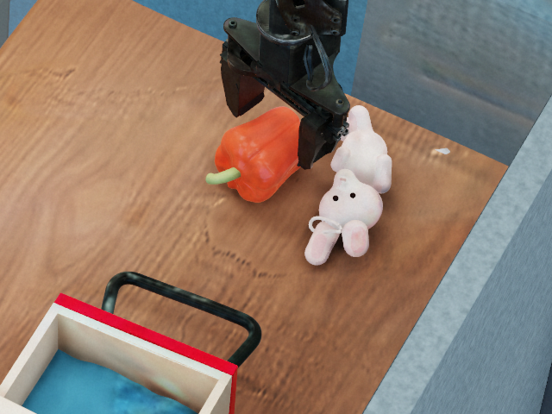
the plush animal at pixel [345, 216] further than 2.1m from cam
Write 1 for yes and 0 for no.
0
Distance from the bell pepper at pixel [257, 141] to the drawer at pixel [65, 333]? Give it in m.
0.20m
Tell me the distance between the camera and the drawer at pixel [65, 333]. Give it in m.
1.56m
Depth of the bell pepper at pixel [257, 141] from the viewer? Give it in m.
1.68m
